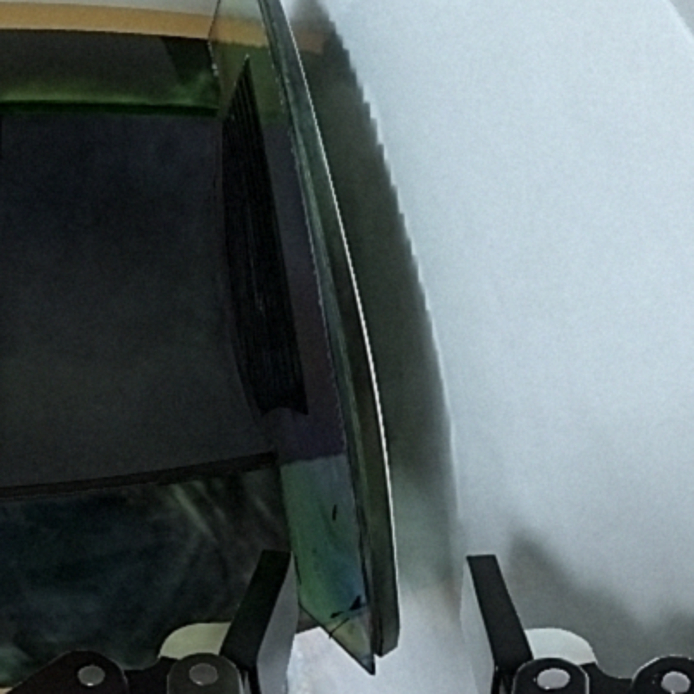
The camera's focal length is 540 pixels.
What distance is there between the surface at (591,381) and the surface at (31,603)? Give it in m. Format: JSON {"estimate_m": 0.173}
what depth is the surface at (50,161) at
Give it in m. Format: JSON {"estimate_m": 0.188}
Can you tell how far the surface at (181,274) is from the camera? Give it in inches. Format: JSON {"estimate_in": 8.5}
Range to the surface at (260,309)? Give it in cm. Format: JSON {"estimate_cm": 17.4}
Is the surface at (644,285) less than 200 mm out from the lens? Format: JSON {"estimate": true}
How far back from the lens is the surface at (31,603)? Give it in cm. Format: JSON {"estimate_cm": 13.9}
